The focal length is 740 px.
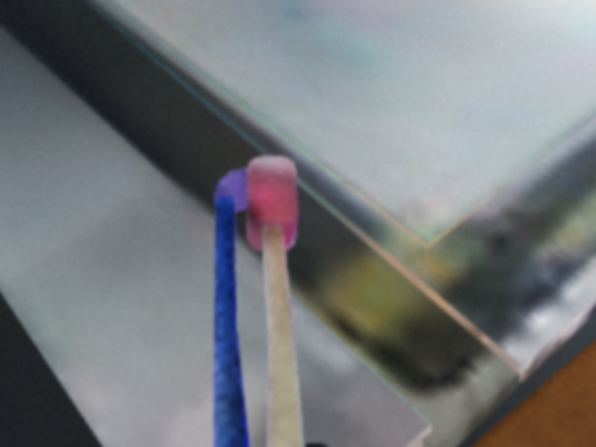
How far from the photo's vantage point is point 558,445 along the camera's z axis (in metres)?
0.21

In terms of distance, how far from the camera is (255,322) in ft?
0.81

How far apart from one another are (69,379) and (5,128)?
13.8 cm

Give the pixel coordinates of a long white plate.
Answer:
(57,164)

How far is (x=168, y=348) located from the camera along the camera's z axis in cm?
24.7

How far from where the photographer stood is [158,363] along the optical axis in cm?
24.4

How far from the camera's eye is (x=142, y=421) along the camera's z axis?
9.18 inches

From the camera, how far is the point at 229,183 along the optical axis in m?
0.13

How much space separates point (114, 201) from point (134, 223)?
1.6 cm

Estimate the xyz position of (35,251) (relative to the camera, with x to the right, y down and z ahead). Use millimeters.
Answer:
(-103, 11, 284)

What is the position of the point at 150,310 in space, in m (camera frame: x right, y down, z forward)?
(-0.052, 0.031, 0.257)

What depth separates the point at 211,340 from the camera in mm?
245

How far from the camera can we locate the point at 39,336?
0.854 ft
